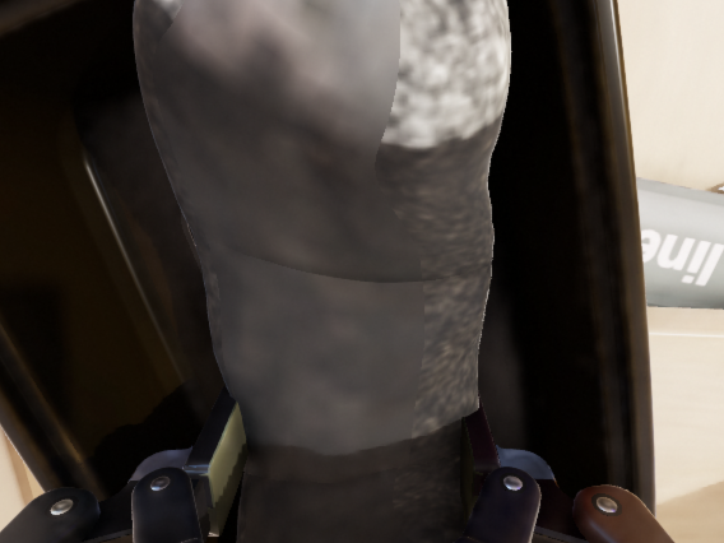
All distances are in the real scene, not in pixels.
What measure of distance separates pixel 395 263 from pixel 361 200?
0.02 metres

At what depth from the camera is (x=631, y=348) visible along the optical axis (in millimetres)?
107

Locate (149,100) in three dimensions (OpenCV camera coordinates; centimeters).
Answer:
(-3.8, -3.1, 9.1)

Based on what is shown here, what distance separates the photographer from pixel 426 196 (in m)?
0.09

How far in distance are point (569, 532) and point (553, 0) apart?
10.3 centimetres

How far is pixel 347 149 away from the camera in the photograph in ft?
0.27

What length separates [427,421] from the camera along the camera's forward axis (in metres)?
0.13

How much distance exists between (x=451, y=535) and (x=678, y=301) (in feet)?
0.41

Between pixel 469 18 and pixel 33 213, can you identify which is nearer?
pixel 469 18

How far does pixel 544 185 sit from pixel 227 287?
0.08m

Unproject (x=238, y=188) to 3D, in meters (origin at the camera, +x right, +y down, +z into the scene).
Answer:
(-0.025, -0.017, 0.101)

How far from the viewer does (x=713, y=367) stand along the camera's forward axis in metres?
0.16

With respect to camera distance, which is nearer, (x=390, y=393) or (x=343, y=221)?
(x=343, y=221)

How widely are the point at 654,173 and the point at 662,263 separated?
3.3 centimetres

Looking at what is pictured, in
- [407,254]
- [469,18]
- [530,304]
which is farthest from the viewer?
[530,304]

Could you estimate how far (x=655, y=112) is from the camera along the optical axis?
16.4cm

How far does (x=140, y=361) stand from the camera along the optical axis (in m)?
0.15

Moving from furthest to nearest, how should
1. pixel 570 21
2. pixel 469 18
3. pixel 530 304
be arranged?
pixel 530 304, pixel 570 21, pixel 469 18

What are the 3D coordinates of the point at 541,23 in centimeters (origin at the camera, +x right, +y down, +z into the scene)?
(3.4, -4.7, 9.3)

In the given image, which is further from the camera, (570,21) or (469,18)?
(570,21)

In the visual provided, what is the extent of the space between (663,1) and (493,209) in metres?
0.09

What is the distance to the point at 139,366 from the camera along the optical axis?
15.0 centimetres

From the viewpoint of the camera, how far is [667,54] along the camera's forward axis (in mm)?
158
